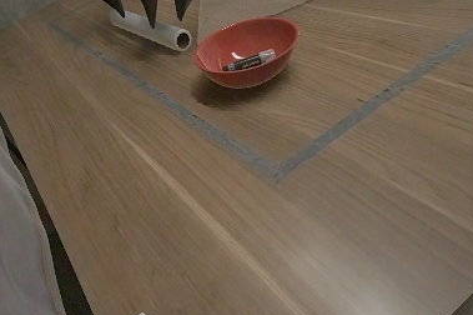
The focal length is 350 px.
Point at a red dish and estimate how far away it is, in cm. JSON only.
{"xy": [258, 35], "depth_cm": 58.8}
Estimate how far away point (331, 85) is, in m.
0.493
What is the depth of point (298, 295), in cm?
30.9
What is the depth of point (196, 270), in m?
0.355
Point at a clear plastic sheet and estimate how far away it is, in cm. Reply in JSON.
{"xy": [226, 6], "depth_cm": 78.5}
